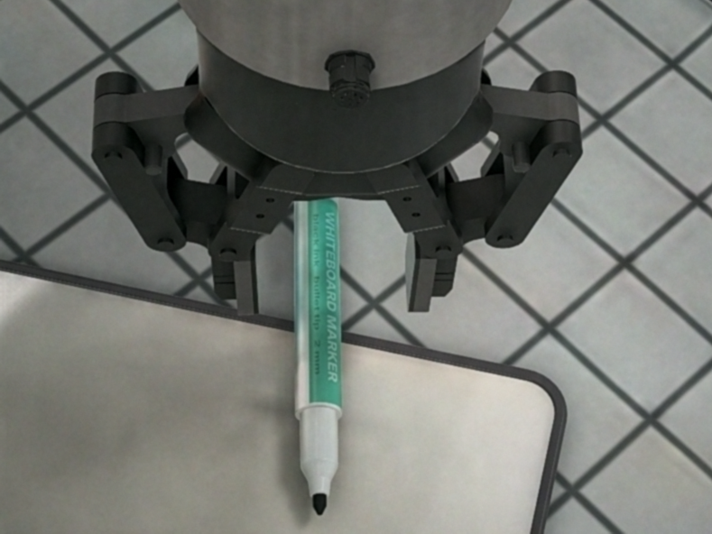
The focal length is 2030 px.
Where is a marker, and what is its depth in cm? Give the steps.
Location: (322, 432)
Endpoints: (295, 357), (340, 356)
Size in the image = sqrt((340 - 295)^2 + (357 - 356)^2) = 45 px
Actual size: about 1.5 cm
Distance from the camera = focal length * actual size / size in the image = 2030 * 1.5 / 45 = 67.7 cm
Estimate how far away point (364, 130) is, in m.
0.50
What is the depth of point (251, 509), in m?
0.65
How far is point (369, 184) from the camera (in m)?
0.57
